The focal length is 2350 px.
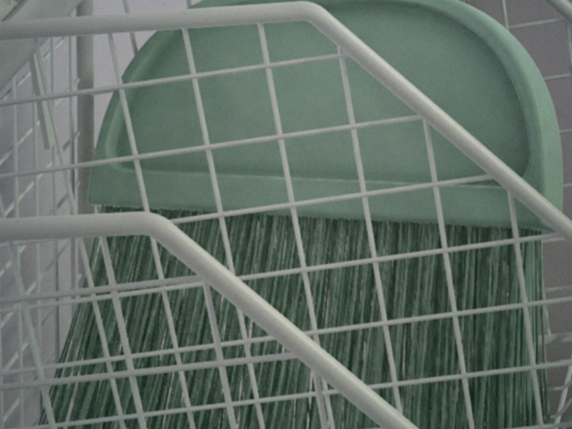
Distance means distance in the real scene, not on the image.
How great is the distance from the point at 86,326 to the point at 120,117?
5.0 centimetres

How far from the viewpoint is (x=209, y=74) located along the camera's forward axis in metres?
0.46

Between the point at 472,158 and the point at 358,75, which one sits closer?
the point at 472,158

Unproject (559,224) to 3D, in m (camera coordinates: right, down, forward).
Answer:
(0.053, 0.002, 0.457)

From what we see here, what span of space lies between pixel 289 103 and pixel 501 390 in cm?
8.6

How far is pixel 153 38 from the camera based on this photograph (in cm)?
55.6

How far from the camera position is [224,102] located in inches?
21.52

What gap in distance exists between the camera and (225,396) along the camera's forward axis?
36.5 centimetres

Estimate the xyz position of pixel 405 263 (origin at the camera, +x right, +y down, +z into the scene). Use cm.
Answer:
(2.6, 1.1, 51.3)

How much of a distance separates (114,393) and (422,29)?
10.7 cm

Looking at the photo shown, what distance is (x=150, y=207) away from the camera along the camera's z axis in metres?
0.55

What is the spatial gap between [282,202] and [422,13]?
5.3cm

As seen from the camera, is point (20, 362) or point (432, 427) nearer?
point (432, 427)

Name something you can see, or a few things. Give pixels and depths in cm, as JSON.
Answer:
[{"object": "white wire basket", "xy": [428, 110], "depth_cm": 45.4}]

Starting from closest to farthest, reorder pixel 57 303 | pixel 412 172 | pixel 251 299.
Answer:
pixel 251 299
pixel 57 303
pixel 412 172

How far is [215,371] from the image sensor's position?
21.14 inches

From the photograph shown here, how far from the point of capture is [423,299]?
0.51 metres

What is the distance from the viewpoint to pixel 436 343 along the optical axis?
20.02 inches
